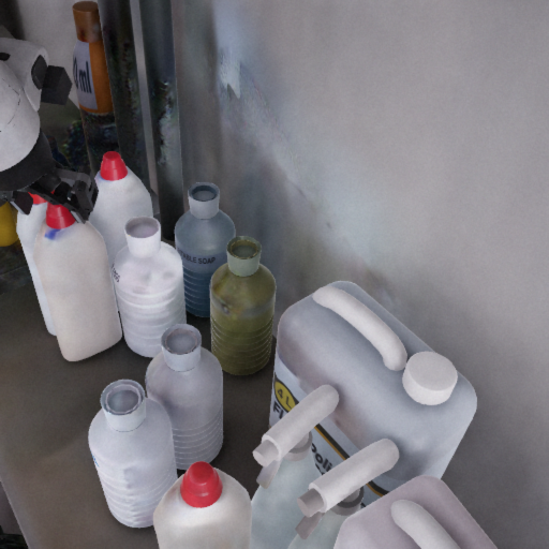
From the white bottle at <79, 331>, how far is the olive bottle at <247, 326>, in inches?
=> ~9.2 inches
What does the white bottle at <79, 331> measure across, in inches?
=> ~3.4 inches
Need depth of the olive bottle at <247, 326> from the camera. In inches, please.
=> ~31.6 inches
